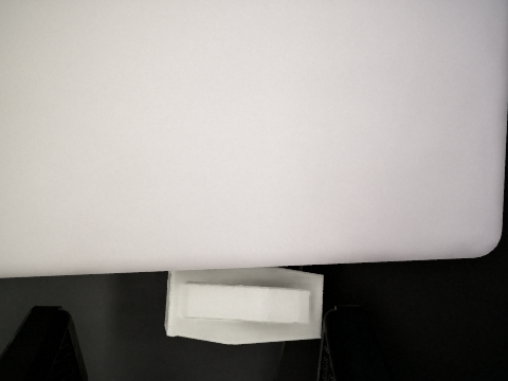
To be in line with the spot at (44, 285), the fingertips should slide 3.3 centimetres to the left.
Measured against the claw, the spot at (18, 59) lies left.
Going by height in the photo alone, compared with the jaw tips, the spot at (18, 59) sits higher.
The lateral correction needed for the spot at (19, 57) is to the left.
